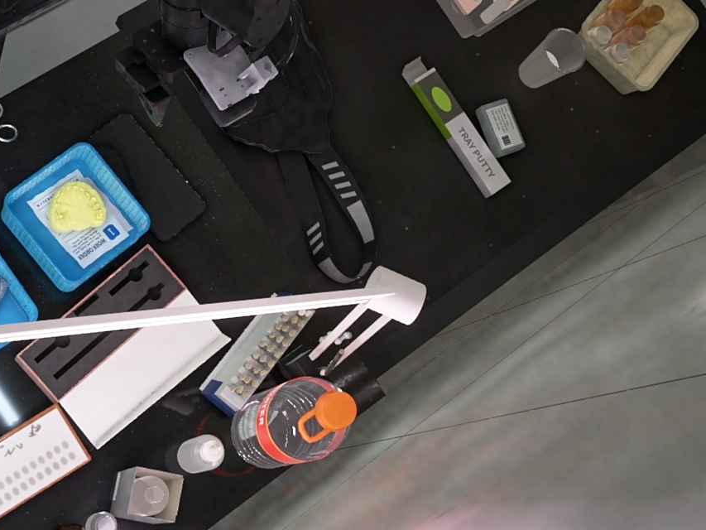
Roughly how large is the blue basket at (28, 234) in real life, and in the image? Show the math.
True size ≈ 14.0 cm
Opposite edges: (28, 252), (118, 178)
Size in the image = √((118 - 28)² + (252 - 178)²) = 117 px
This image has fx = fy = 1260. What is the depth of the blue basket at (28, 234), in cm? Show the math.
Distance = focal length · true size / size in the image = 1260 · 14.0 / 117 = 150.8 cm
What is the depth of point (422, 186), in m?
1.777
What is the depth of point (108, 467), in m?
1.501
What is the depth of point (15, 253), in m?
1.520
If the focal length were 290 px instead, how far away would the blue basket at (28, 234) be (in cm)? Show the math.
Distance = focal length · true size / size in the image = 290 · 14.0 / 117 = 34.7 cm
